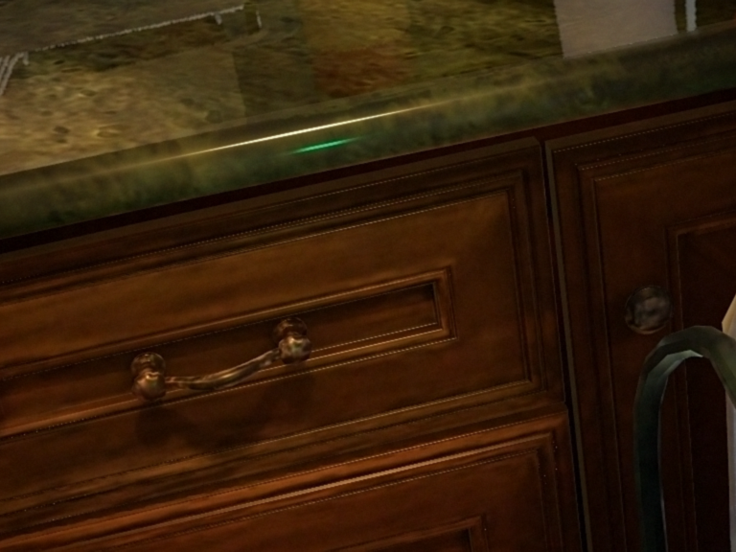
Measured point to point, point [159, 56] and the cabinet drawer at pixel [404, 331] are 20.3 cm apart.
Measured from the camera, the cabinet drawer at pixel [404, 331] is 90.0 cm away.
The scene depth at point [526, 39] is 86.2 cm.
